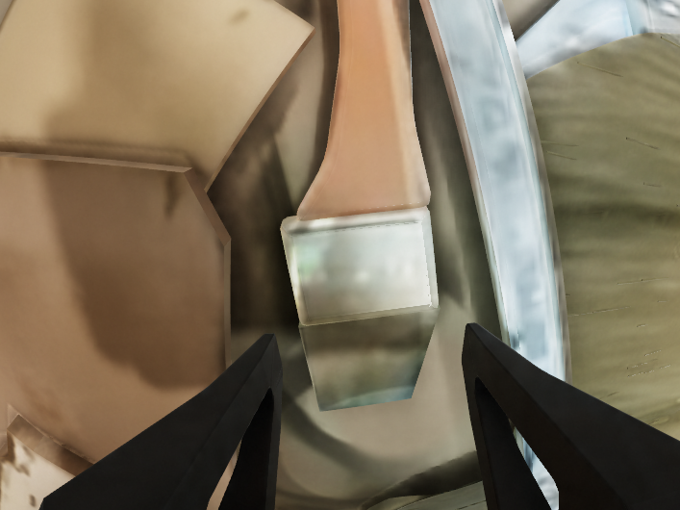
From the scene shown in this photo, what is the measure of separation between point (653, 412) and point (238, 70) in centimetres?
17.2

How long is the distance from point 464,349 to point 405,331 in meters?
0.020

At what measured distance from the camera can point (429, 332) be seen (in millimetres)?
129

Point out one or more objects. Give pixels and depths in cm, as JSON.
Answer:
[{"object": "light wooden board", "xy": [106, 71], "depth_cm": 10.3}]

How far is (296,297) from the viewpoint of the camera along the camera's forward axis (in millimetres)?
122

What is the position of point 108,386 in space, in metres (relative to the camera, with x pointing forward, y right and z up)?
(0.126, -0.077, -0.042)

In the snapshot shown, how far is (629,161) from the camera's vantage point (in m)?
0.104

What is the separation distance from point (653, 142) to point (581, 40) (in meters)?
0.037

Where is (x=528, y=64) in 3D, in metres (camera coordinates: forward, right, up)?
(0.109, 0.053, 0.055)

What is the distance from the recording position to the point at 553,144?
4.29 inches

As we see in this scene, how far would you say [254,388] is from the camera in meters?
0.089

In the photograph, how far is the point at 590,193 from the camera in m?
0.109

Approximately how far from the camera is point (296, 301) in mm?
123

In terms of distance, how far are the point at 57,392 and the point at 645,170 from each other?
20.3cm

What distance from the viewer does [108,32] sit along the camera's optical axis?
99 millimetres
